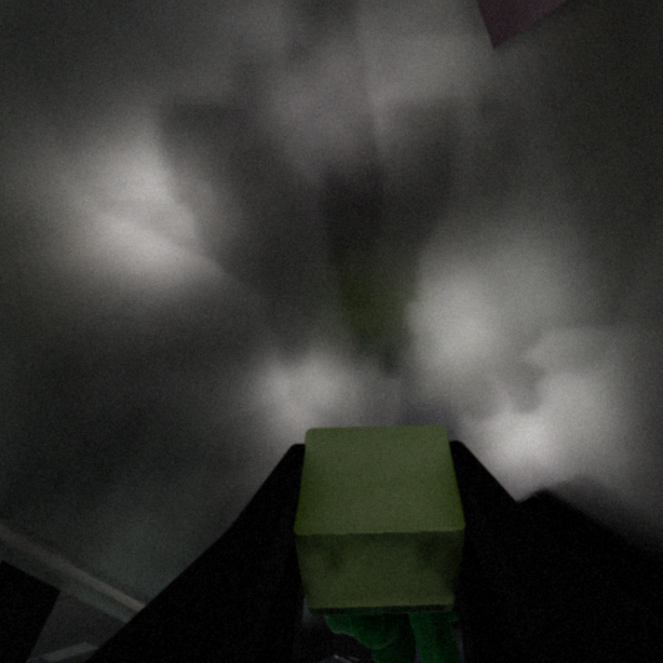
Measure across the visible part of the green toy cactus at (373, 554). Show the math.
Real size ≈ 3.0 cm
Opposite edges: (297, 554), (461, 554)
Apparent size = 461 - 297 = 164 px
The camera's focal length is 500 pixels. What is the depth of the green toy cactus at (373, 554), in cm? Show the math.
Depth = focal length * real size / apparent size = 500 * 3.0 / 164 = 9.1 cm
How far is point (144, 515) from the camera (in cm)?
18.8
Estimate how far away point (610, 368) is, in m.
0.144
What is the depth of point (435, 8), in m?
0.089
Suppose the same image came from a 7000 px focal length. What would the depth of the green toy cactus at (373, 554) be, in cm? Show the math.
Depth = focal length * real size / apparent size = 7000 * 3.0 / 164 = 128.0 cm
